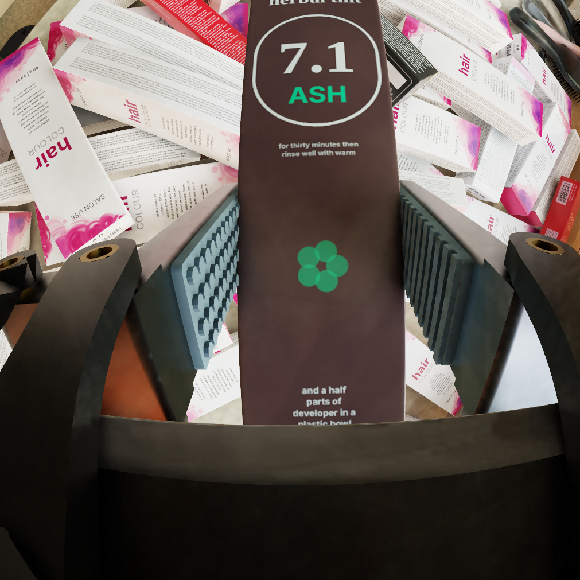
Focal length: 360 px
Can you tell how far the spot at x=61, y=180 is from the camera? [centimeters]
17.8 centimeters
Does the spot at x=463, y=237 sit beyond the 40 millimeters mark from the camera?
yes
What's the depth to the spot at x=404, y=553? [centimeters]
1.5 centimeters
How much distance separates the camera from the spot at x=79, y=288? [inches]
1.4 inches
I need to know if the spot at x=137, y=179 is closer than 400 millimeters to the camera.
yes
